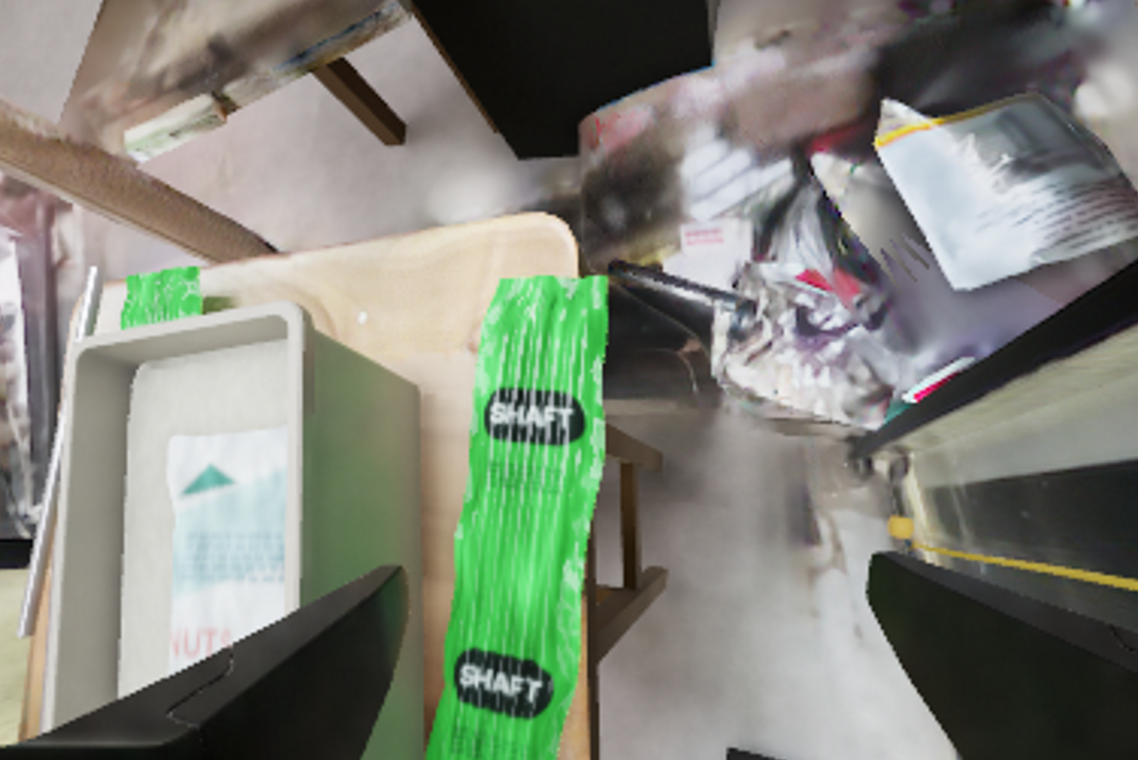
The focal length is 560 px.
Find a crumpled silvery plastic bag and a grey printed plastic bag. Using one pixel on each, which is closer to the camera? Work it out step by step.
Crumpled silvery plastic bag: pixel (815, 334), depth ≈ 75.0 cm
Grey printed plastic bag: pixel (1036, 210), depth ≈ 59.5 cm
Depths: 59.5 < 75.0
Closer: grey printed plastic bag
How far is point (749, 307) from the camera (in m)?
0.805
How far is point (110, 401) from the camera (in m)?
0.230
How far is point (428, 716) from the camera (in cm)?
25.7
